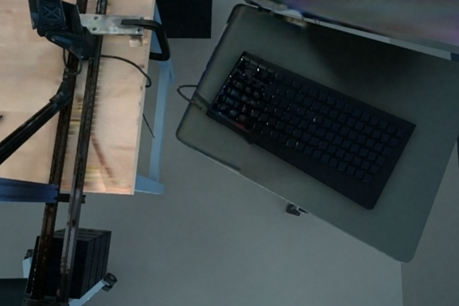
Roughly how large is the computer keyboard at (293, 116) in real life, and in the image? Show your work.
True size ≈ 37.2 cm
Opposite edges: (225, 81), (394, 168)
Size in pixels = sqrt((394 - 225)^2 + (168 - 81)^2) = 190 px
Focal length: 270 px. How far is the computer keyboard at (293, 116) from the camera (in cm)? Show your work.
Distance = focal length * true size / size in pixels = 270 * 37.2 / 190 = 52.9 cm
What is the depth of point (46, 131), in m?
0.647
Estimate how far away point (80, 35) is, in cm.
56.8
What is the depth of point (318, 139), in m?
0.532
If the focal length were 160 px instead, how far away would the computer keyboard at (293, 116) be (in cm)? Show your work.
Distance = focal length * true size / size in pixels = 160 * 37.2 / 190 = 31.3 cm
